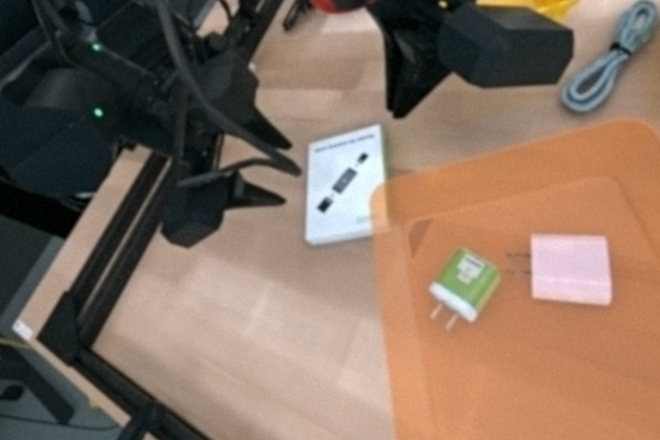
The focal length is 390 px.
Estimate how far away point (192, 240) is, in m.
0.307
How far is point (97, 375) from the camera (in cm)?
41.1
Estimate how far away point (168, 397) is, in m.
0.377
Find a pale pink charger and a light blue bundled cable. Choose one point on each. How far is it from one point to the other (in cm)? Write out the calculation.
Pale pink charger: pixel (581, 259), depth ≈ 25.4 cm
Light blue bundled cable: pixel (634, 16), depth ≈ 33.5 cm
Gap in the image plane ≈ 21.7 cm
Depth gap = 33.5 - 25.4 = 8.1 cm
Total distance = sqrt(gap in the image plane^2 + depth gap^2) = sqrt(21.7^2 + 8.1^2) = 23.2 cm
